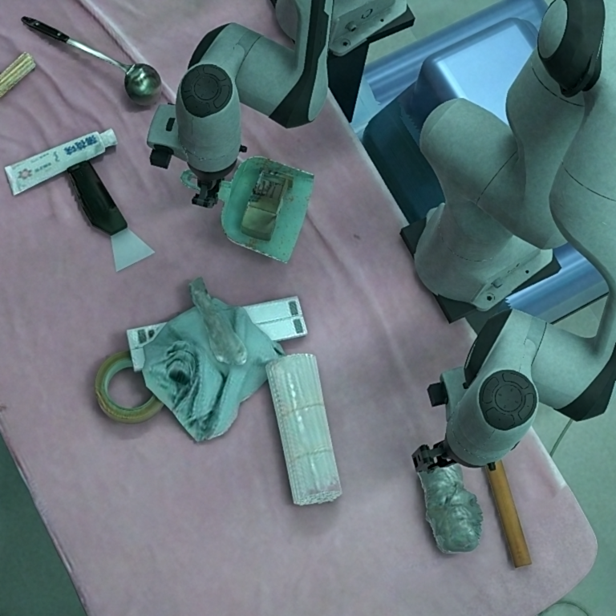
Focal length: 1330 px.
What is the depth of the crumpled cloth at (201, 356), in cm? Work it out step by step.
Real span ≈ 16.8 cm
Opposite edges: (167, 322), (244, 399)
Span in pixels = √((244 − 167)² + (399 − 322)²) = 109 px
Distance = focal length × real span / span in pixels = 1330 × 16.8 / 109 = 205.0 cm
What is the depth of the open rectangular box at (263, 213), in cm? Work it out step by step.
Real span ≈ 11.0 cm
Opposite edges: (254, 238), (278, 172)
Span in pixels = √((278 − 254)² + (238 − 172)²) = 70 px
Distance = focal length × real span / span in pixels = 1330 × 11.0 / 70 = 209.0 cm
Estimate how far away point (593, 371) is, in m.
1.606
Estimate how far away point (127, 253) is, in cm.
210.6
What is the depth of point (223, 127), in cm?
176.1
